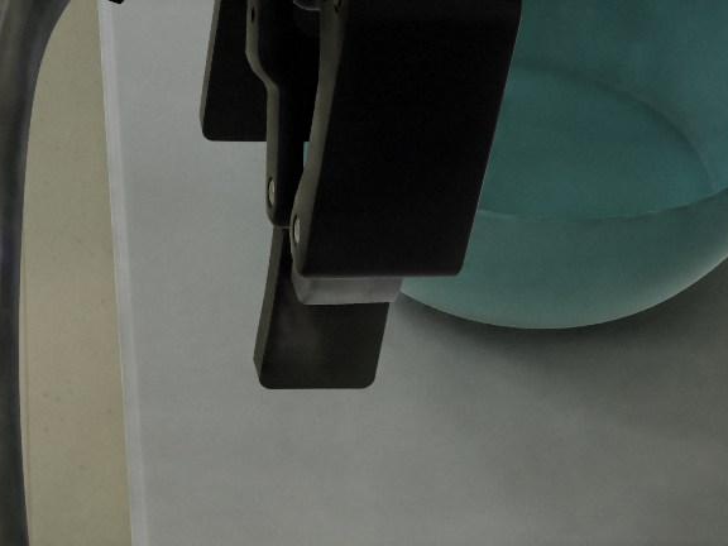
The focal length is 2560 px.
How far away does the point at <282, 536> sit from the point where this was shot? Depth: 68.6 cm.
What distance separates the point at <604, 451> from the camera? That's 71.2 cm.
how far is it the point at <282, 536> to the point at <199, 499> The distance is about 2.6 cm.
Estimate the camera's range to the point at <199, 499>. 69.4 cm from the camera.
distance camera the point at <156, 231> Around 77.0 cm.
